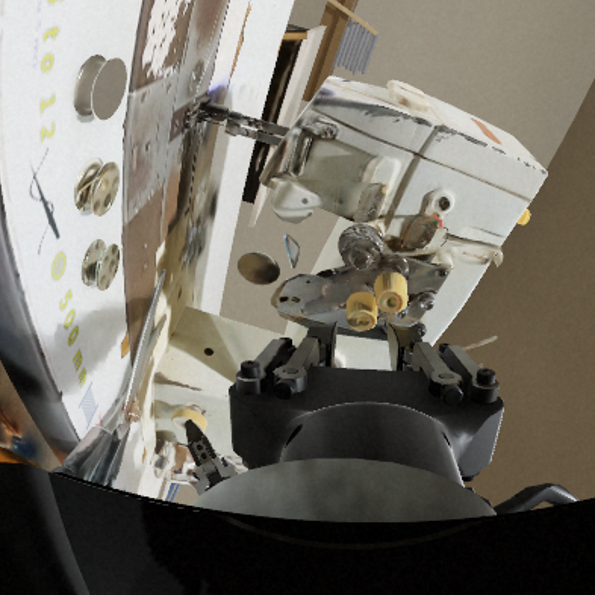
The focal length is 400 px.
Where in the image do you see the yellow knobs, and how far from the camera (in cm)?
(383, 289), 23.2 cm

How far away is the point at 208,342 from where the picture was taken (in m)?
0.428

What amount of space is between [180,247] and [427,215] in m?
0.222

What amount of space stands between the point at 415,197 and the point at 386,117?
5.5cm

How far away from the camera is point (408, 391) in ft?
0.425

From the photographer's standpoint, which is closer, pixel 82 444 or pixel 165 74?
pixel 165 74

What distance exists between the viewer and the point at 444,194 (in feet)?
0.750

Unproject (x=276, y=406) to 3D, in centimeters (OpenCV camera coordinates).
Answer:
(-0.7, 3.4, 12.0)

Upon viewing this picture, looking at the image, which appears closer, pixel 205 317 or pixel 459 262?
pixel 459 262

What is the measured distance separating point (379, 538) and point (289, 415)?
0.102 metres

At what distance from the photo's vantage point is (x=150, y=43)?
5.94 inches

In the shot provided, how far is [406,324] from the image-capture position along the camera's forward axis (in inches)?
11.47

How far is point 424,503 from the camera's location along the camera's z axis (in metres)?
0.045

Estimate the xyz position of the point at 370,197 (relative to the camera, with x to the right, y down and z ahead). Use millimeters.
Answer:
(44, -61, 235)

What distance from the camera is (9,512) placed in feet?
0.048

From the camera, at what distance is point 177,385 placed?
1.270 ft

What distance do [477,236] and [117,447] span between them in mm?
297

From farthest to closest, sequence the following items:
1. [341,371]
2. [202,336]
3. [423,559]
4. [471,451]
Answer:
[202,336] → [341,371] → [471,451] → [423,559]
